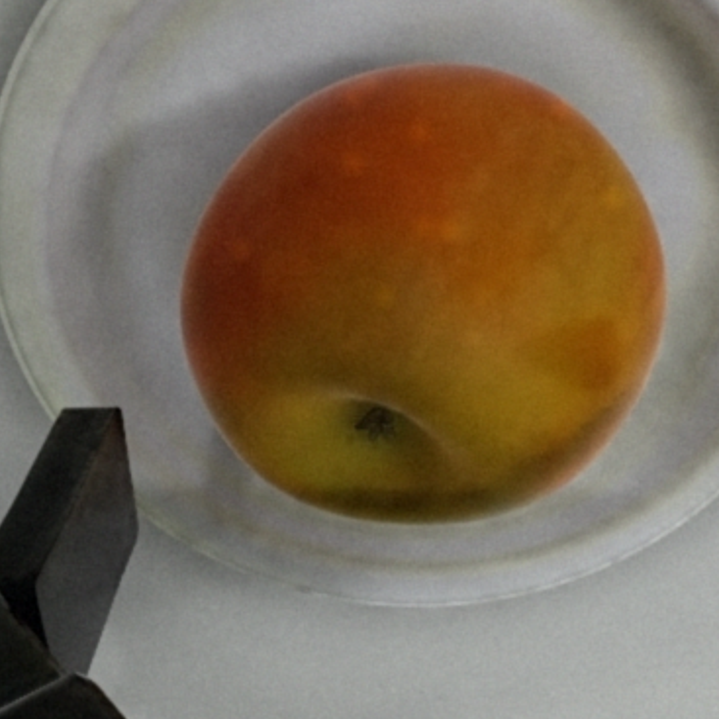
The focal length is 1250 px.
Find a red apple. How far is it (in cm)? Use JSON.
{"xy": [441, 281], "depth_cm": 16.6}
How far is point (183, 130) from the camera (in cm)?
22.1
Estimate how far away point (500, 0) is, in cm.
21.0
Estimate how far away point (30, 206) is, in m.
0.212
